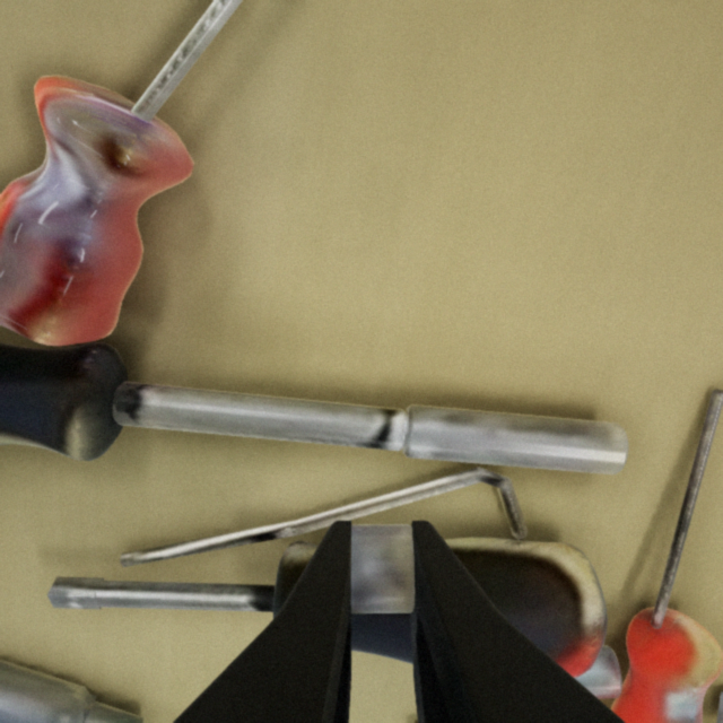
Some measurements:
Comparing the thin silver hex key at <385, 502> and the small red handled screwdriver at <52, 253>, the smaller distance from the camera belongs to the small red handled screwdriver.
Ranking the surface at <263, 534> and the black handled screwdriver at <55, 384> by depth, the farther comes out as the surface at <263, 534>.
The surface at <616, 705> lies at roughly 0.183 m from the camera.
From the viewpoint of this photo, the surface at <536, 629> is 0.142 m away.
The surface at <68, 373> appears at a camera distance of 0.123 m.
